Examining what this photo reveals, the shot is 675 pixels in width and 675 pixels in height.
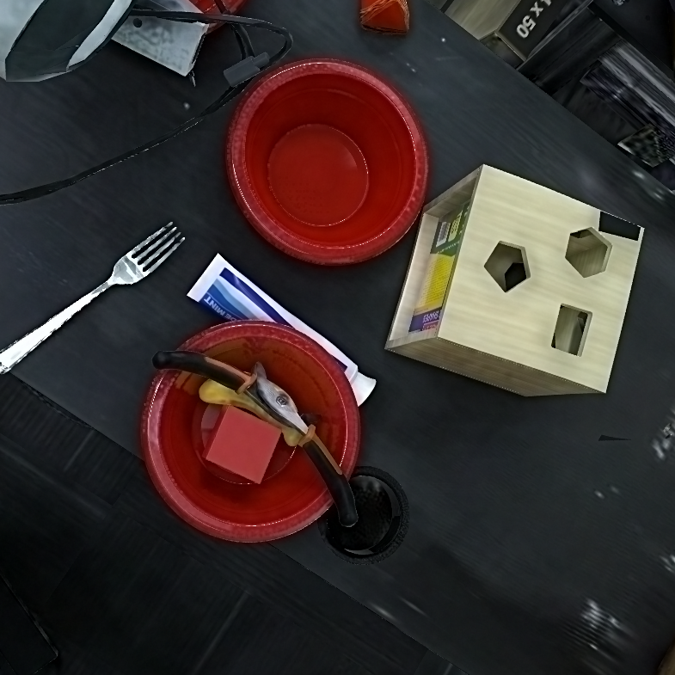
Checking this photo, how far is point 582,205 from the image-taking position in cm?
67.1

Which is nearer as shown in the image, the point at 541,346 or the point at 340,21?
the point at 541,346

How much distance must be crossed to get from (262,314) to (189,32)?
246 mm

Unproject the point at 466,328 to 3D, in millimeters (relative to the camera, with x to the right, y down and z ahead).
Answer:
(96, -7, 638)

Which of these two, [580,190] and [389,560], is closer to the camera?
[389,560]

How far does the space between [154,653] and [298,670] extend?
9.53 inches

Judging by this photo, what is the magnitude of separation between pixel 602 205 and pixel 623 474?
259 mm

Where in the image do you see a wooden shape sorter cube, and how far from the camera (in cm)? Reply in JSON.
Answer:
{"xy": [503, 217], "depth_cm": 65.4}

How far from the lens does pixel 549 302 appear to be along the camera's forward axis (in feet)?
2.153

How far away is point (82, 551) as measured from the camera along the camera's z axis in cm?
137.4

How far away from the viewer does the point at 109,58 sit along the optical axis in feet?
2.410

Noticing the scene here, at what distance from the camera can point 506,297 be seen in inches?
25.52

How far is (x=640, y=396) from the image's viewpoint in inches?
32.49

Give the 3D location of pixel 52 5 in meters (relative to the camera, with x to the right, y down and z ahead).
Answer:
(-0.136, -0.159, 0.408)

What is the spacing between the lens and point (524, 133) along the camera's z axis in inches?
32.41

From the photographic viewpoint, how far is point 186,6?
539 mm

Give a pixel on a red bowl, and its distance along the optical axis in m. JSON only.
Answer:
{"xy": [344, 186], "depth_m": 0.773}

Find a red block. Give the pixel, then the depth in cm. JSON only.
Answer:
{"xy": [254, 444], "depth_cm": 68.2}

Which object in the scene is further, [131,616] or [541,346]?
[131,616]

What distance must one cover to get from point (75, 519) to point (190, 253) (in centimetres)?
79.5
